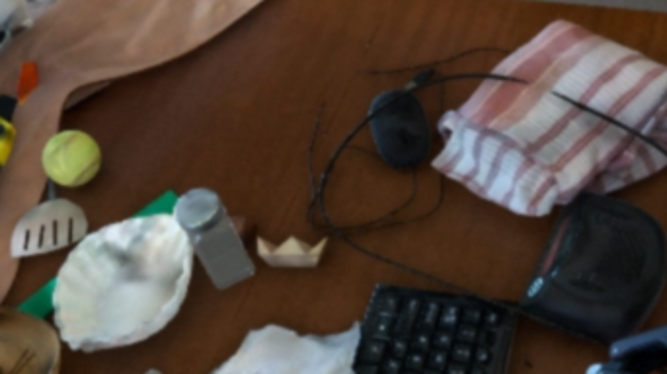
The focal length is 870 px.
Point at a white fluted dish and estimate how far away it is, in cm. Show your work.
Position in the image: (141, 263)
Edges: (52, 304), (192, 262)
Apparent size = sqrt((192 - 52)^2 + (304 - 262)^2) = 146 px
Real size ≈ 14.3 cm
Depth = focal length * real size / apparent size = 870 * 14.3 / 146 = 85.2 cm
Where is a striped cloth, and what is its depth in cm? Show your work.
Position in the image: (560, 141)
Edges: (477, 196), (653, 62)
Apparent size = sqrt((653 - 477)^2 + (196 - 62)^2) = 221 px
Real size ≈ 21.4 cm
Depth = focal length * real size / apparent size = 870 * 21.4 / 221 = 84.2 cm
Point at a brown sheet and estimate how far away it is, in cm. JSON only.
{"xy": [137, 6], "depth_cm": 118.7}
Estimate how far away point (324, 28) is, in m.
1.10
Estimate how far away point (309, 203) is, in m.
0.92
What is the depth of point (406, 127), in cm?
92.3
